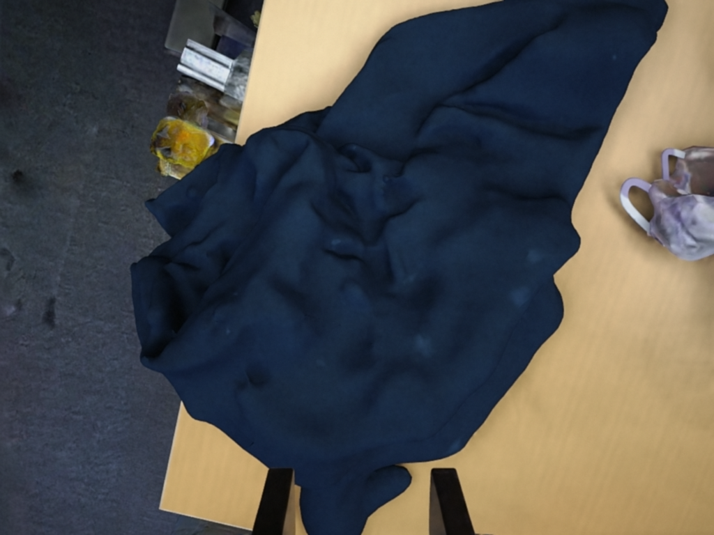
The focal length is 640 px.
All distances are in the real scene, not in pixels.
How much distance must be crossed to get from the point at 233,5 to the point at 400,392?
0.915 meters

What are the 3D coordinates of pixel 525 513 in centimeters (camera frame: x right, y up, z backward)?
(10.3, -15.1, -39.4)

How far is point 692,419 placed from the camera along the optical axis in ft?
1.243

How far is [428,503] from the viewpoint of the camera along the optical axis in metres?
0.393

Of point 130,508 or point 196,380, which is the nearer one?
point 196,380

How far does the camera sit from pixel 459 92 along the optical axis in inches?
12.90

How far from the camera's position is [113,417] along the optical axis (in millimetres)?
1182

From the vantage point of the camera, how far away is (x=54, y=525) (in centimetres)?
123.4

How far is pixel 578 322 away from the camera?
36.6 centimetres

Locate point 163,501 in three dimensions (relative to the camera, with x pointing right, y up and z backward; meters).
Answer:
(-0.118, -0.144, -0.394)

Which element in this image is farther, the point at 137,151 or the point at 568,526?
the point at 137,151

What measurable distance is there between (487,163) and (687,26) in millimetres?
127

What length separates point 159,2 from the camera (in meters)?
1.021

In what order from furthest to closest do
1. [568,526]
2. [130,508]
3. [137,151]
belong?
[130,508], [137,151], [568,526]

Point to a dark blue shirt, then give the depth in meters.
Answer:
[364, 216], 0.299 meters

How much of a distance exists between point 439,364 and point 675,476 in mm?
212

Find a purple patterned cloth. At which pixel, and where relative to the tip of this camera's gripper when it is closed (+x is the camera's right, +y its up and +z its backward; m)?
[677, 228], offset (0.159, 0.085, -0.139)

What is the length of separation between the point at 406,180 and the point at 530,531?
24.3 centimetres

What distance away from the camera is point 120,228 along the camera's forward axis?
1103 mm
